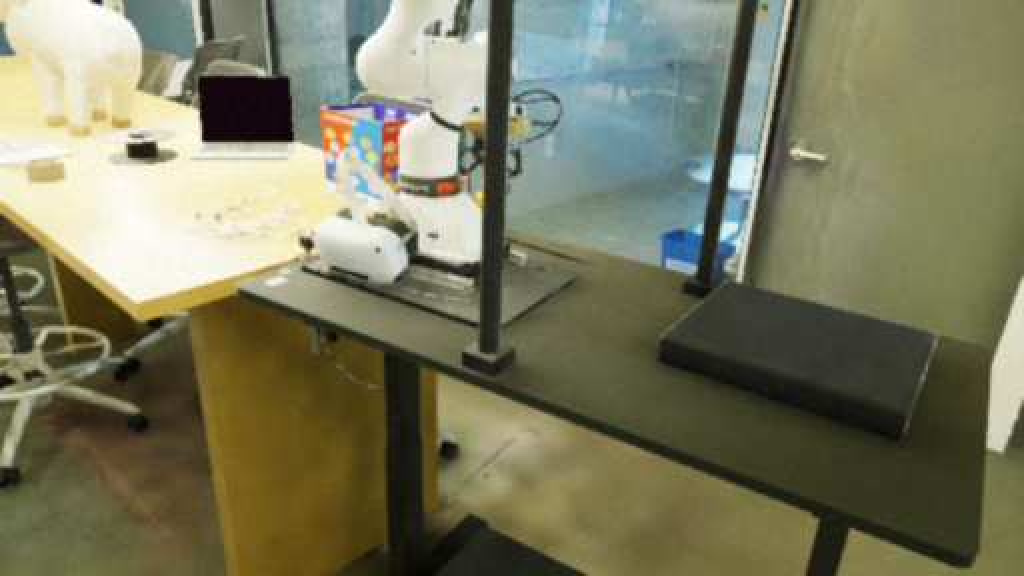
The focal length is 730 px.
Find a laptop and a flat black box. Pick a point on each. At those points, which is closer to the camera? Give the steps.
Laptop: at (235, 107), depth ≈ 242.0 cm
Flat black box: at (759, 333), depth ≈ 114.7 cm
Comparison: 114.7 < 242.0
Closer: flat black box
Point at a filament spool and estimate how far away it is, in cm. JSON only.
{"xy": [137, 139], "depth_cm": 219.7}
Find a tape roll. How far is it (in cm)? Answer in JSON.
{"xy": [45, 167], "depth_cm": 197.1}
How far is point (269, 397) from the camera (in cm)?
170.1
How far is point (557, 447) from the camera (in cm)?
262.9
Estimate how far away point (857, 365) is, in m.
1.06
